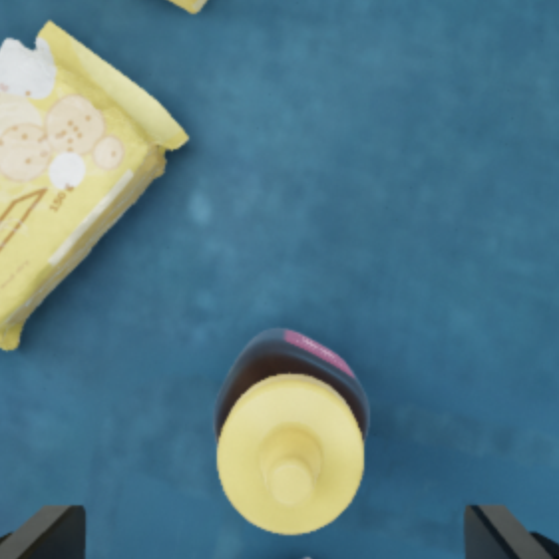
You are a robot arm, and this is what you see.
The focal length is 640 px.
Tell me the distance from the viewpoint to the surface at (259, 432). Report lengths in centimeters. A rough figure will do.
18 cm
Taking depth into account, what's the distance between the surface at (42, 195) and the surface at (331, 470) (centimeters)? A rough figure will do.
18 cm
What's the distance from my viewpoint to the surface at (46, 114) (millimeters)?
285 mm
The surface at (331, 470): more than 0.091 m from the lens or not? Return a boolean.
True
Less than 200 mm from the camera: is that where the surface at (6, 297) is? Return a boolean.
False
